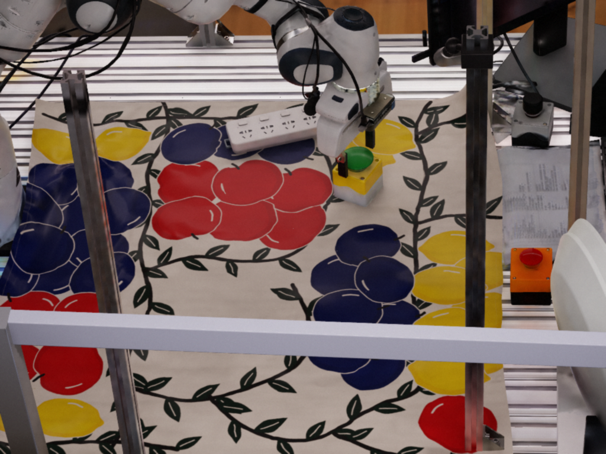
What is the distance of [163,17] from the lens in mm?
4866

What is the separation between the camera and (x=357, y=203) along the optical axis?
12.992ft

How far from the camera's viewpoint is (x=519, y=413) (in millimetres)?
3584

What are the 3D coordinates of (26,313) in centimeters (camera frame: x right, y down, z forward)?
(-36.6, 11.5, 283.8)

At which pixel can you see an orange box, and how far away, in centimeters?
(538, 265), 372.2 centimeters

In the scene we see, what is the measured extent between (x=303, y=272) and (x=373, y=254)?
0.431ft

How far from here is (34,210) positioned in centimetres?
397.1

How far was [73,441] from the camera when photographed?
3596mm

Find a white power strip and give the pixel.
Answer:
(251, 130)

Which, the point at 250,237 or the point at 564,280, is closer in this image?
the point at 564,280

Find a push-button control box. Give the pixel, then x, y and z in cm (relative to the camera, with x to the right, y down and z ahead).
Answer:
(537, 119), at (43.7, -20.2, 400.4)

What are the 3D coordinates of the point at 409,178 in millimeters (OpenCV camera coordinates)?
(198, -91, 4005)

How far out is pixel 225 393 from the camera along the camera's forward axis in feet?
11.987

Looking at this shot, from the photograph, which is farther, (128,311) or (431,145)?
(431,145)

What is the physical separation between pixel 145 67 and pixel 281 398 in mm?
936

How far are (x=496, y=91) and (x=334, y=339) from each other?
1.457m

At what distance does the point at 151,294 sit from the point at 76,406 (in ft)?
0.921

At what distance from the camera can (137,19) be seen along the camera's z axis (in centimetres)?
479.7

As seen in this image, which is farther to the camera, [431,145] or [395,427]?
[431,145]

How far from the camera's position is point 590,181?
3.950 metres
